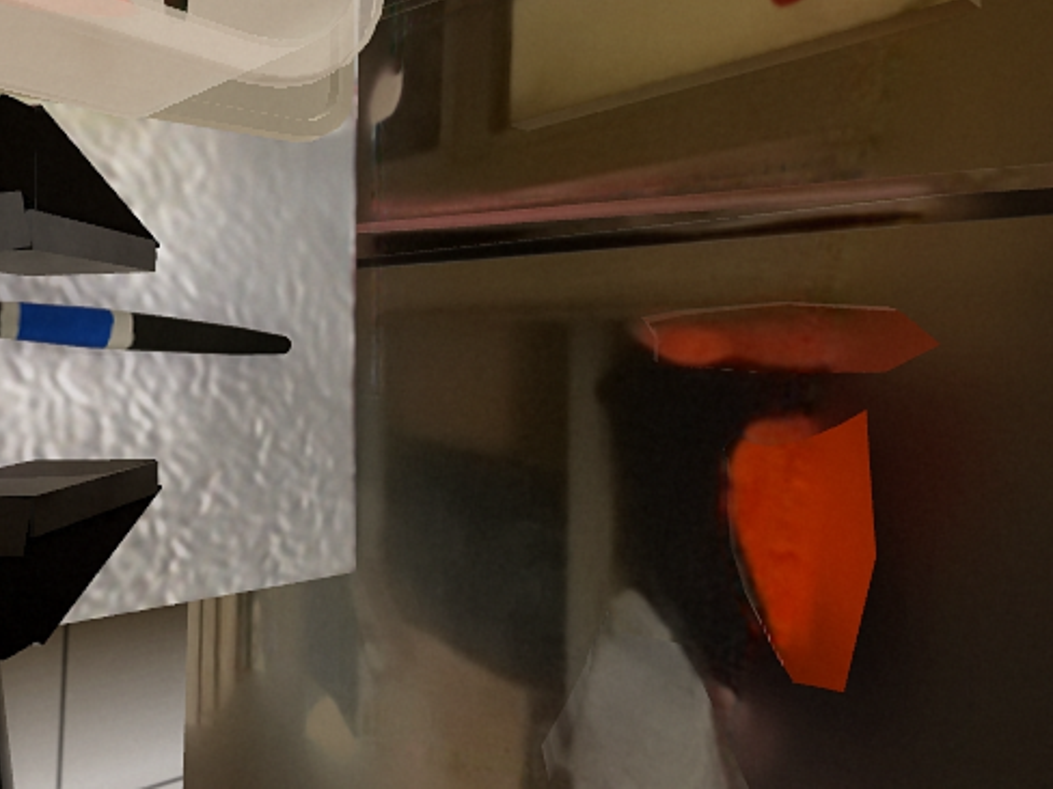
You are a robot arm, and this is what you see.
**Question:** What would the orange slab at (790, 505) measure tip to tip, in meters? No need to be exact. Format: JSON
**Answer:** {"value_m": 0.10}

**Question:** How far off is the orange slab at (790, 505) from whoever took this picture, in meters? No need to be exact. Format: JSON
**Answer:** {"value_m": 0.34}

